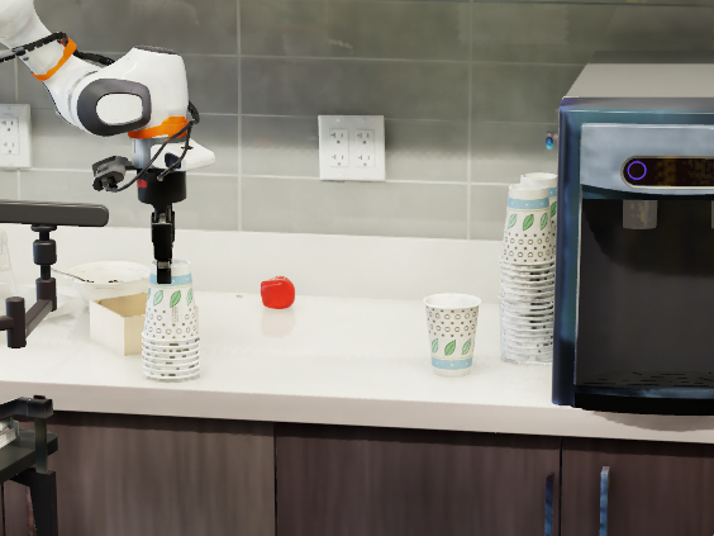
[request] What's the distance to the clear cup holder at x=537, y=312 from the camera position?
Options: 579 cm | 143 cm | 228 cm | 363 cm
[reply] 363 cm
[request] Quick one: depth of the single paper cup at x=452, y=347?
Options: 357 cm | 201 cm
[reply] 357 cm
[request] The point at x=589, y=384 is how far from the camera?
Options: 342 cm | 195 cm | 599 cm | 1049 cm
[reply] 342 cm
